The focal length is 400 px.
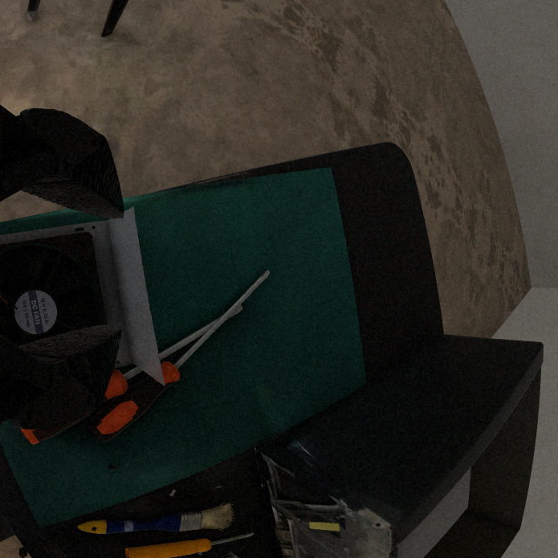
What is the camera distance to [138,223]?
1.199ft

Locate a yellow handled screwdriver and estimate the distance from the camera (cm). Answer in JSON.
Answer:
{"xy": [160, 550], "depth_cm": 36.5}

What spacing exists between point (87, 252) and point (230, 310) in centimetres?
16.2

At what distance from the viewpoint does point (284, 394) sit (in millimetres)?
476

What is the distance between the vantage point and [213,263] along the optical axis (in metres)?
0.416

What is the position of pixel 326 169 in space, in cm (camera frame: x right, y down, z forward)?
(6.5, -14.4, 51.5)

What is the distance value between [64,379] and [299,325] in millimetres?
380

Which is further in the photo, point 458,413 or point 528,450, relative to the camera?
point 528,450

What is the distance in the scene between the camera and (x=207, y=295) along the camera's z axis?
412 mm

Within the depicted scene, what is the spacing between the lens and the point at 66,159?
4.65 inches

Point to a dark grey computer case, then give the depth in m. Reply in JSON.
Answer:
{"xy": [371, 491], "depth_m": 0.343}

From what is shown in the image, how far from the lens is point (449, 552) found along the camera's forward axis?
0.604 m

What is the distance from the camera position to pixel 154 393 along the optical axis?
35.4 centimetres

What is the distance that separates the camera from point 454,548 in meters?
0.610

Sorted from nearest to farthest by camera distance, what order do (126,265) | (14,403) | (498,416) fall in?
(14,403) < (126,265) < (498,416)

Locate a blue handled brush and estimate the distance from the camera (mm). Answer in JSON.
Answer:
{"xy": [192, 519], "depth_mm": 394}

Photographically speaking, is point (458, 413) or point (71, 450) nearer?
point (71, 450)

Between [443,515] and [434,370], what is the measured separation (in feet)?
0.731

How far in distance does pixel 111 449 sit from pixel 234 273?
227 mm

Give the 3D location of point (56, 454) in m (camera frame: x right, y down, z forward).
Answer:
(-0.205, 0.173, 0.315)
